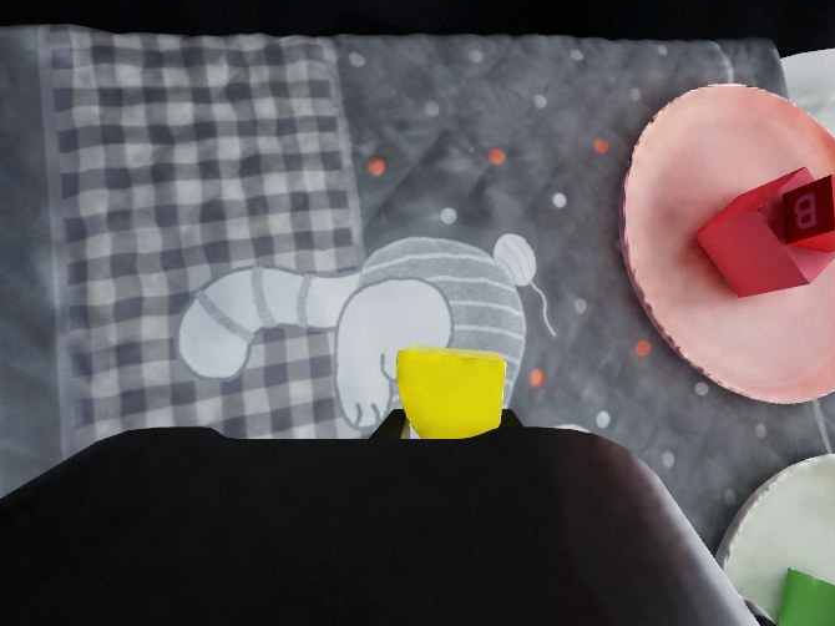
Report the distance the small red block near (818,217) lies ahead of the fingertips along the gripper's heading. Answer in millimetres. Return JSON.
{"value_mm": 139}

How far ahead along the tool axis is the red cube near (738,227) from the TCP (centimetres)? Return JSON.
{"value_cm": 16.7}

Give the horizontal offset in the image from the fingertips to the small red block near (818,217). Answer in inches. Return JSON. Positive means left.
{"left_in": -7.2}

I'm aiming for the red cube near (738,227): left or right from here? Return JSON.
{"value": "right"}

